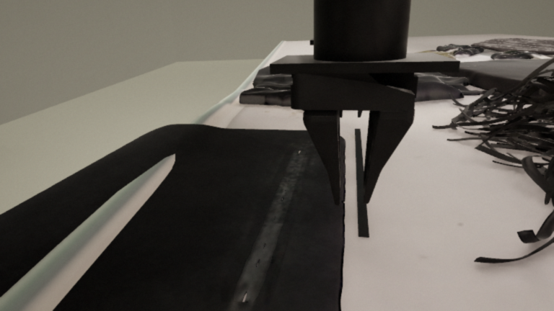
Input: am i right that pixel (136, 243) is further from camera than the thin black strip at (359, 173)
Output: nope
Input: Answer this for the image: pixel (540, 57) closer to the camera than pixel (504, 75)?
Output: nope
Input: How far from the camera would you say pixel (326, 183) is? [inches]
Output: Roughly 14.1 inches.
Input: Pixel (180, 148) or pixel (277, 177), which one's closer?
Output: Should be pixel (277, 177).
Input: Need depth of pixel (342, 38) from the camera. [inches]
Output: I'd estimate 7.9 inches.
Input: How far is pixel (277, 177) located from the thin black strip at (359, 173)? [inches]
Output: ~3.4 inches
